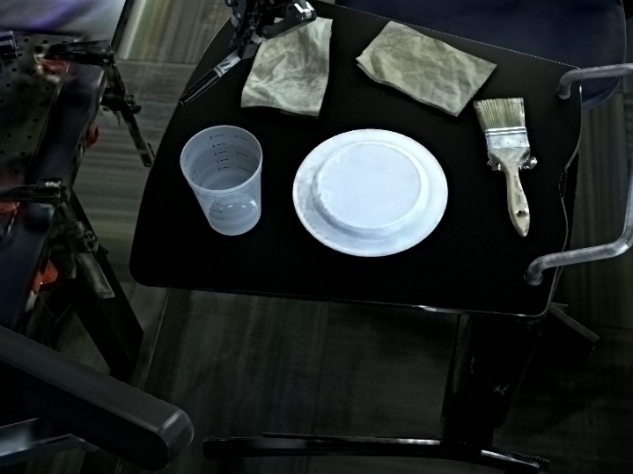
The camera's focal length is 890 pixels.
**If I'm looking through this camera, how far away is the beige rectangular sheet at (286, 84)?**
1.181 m.

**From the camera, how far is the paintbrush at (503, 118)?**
1.129 m.

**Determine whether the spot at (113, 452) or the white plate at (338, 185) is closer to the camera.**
The spot at (113, 452).

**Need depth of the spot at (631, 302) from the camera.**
1.769 m.

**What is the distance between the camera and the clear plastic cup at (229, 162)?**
1.066 m.

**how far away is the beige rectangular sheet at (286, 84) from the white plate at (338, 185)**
0.179 m.

